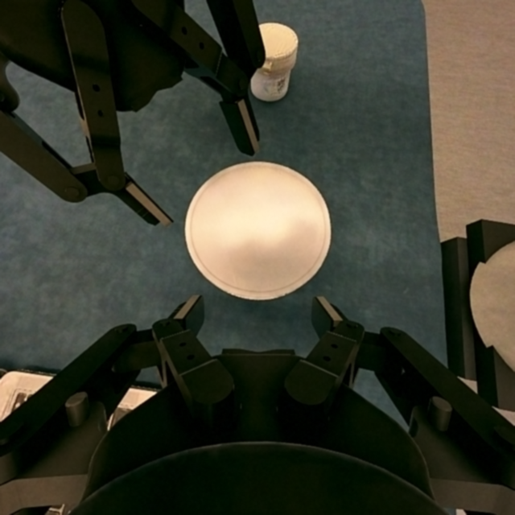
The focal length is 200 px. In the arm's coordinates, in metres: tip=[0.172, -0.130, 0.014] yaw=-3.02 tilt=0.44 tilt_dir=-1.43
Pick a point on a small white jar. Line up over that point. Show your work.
Small white jar: pixel (277, 85)
Going straight down, the gripper lands at: (257, 306)
Gap right in the picture: about 0.018 m
Gap up in the picture: about 0.256 m
Picture right, in the arm's axes = (cos(yaw), sin(yaw)) = (cos(-3.02), sin(-3.02)) = (-0.993, -0.121)
Picture up, in the arm's axes = (-sin(yaw), cos(yaw)) = (0.121, -0.993)
Move = gap right * picture right + gap up * picture up = 0.018 * (-0.993, -0.121) + 0.256 * (0.121, -0.993) = (0.013, -0.256) m
Goal = tip + move = (0.172, -0.130) + (0.013, -0.256) = (0.185, -0.386) m
Length of the move = sqrt(0.013^2 + (-0.256)^2) = 0.256 m
Already lined up (within 0.02 m)? 0.256 >= 0.02, so no
